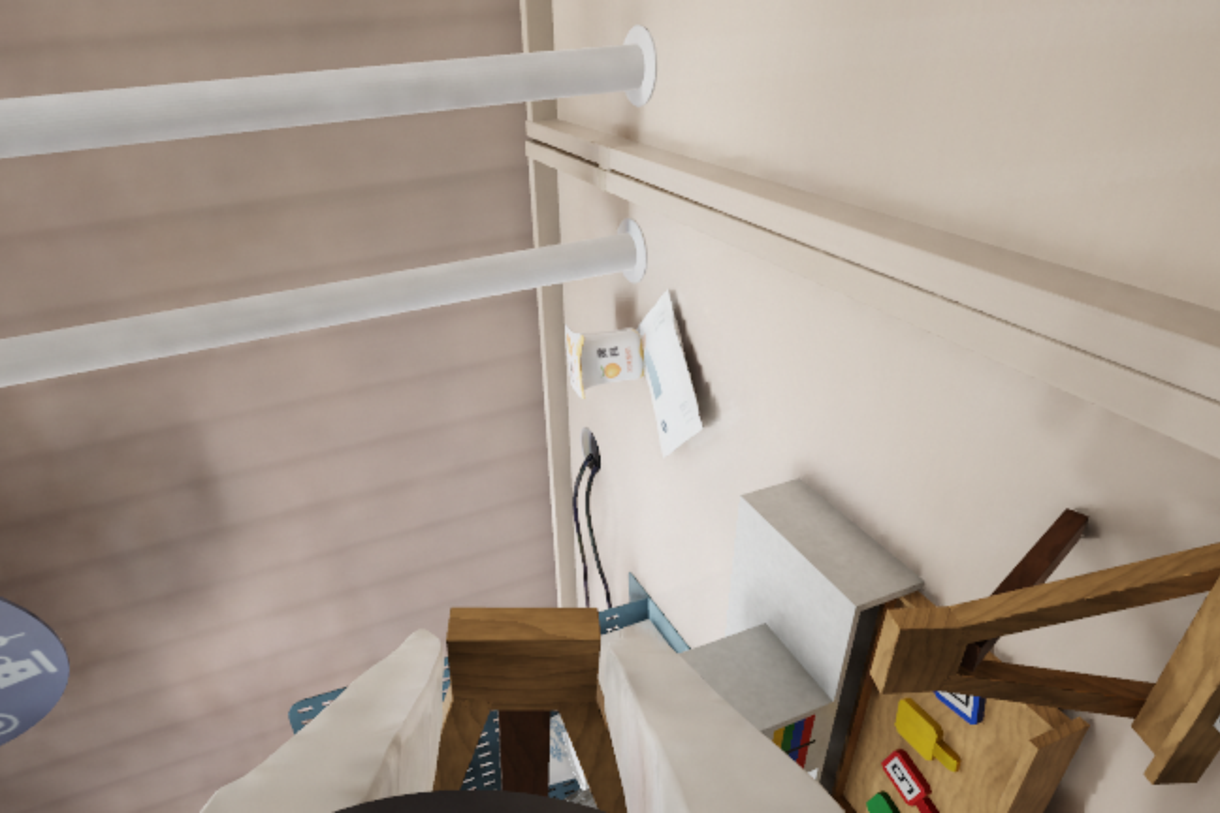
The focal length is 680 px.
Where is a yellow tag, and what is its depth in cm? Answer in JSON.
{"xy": [912, 716], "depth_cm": 38.2}
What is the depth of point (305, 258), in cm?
71.5
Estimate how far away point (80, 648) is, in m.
0.834
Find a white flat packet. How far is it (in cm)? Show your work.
Position in the image: (684, 420)
Edges: (654, 306), (683, 443)
Span in pixels = √((683 − 654)² + (443 − 306)²) = 140 px
Real span ≈ 11.9 cm
Distance from the camera = focal length × real span ÷ span in pixels = 680 × 11.9 ÷ 140 = 57.8 cm
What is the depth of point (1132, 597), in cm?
21.3
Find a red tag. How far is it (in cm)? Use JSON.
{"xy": [908, 780], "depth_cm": 39.8}
